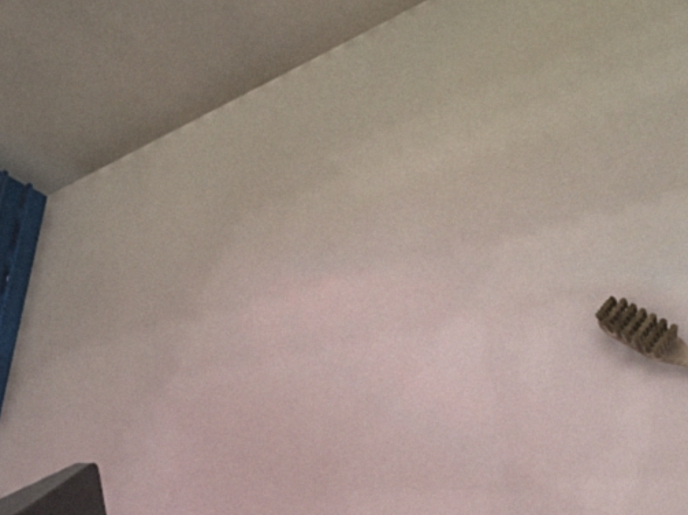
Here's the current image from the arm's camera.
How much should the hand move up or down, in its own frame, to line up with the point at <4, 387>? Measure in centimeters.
Down: 14.9 cm
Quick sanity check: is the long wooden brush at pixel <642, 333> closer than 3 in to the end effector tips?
No
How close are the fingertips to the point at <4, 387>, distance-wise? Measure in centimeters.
About 40.8 cm
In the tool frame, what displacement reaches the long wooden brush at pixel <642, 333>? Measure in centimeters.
Right: 8.7 cm / down: 1.8 cm / forward: 9.7 cm
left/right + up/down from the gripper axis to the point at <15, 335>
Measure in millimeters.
Left: 241 mm / down: 122 mm
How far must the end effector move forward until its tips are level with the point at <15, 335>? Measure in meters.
About 0.326 m
